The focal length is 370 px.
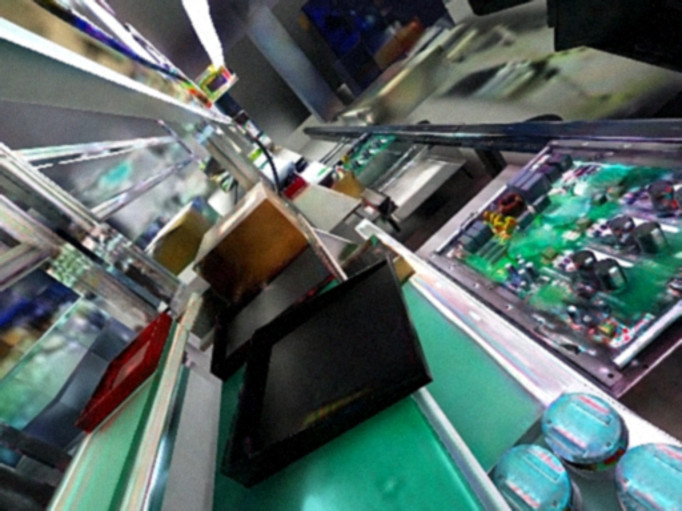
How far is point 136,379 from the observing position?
0.590 m

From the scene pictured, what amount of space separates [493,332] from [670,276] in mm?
191

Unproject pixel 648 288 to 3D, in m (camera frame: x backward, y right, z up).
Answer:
(-0.401, 0.329, -0.035)

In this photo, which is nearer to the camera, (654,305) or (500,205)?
(654,305)

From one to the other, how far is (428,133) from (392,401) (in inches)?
41.09

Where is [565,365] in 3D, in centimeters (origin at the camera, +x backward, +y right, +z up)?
(-39.3, 23.6, -11.6)

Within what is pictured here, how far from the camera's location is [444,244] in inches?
27.15

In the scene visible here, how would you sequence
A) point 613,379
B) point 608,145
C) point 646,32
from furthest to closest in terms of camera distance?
point 608,145, point 613,379, point 646,32

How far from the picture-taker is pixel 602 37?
0.197 metres

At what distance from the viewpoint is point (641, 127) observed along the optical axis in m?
0.560

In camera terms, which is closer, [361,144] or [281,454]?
[281,454]

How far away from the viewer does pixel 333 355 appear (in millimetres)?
357

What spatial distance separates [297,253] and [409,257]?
243 mm

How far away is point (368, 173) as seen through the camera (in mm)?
1674

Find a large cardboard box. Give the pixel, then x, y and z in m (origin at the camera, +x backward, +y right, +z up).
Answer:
[232,241], at (-0.595, -0.173, 0.022)

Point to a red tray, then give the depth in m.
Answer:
[117, 373], 0.741 m

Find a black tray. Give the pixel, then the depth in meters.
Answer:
(366, 346), 0.333 meters

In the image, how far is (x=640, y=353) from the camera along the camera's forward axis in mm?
360

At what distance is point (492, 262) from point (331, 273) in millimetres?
276

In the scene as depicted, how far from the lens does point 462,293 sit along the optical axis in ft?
1.875
